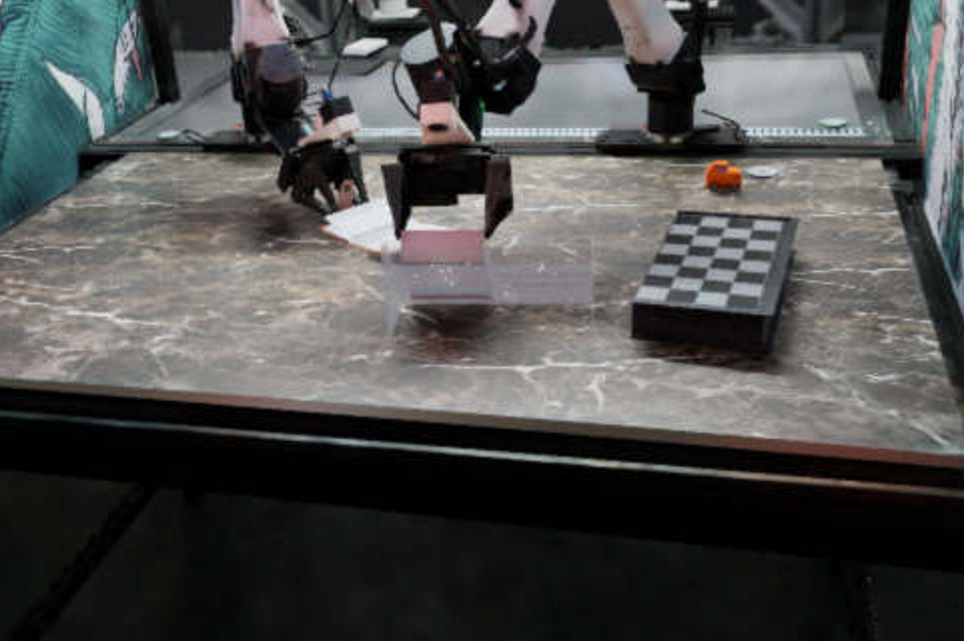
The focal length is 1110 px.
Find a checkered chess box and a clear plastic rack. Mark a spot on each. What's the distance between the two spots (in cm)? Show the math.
Checkered chess box: pixel (738, 297), depth ≈ 102.0 cm
Clear plastic rack: pixel (492, 265), depth ≈ 103.7 cm
Offset in the image plane ≈ 22.7 cm
Depth offset = 103.7 - 102.0 = 1.7 cm
Total distance = √(offset in the image plane² + depth offset²) = √(22.7² + 1.7²) = 22.8 cm
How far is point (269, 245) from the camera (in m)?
1.35
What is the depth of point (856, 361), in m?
0.97
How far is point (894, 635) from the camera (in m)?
1.71
